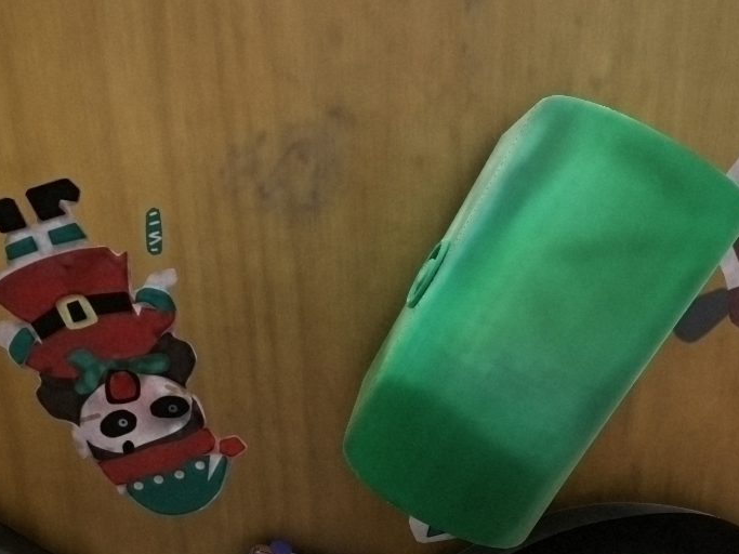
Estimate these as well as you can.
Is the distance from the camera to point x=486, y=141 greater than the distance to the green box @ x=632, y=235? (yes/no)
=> yes
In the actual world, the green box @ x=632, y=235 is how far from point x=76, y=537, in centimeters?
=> ~28.5 centimeters
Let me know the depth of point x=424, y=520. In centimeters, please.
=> ~15.4 centimeters
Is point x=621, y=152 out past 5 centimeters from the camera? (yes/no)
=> yes
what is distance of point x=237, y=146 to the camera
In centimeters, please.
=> ~21.9 centimeters
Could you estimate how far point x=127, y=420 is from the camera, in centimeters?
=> ~24.2 centimeters
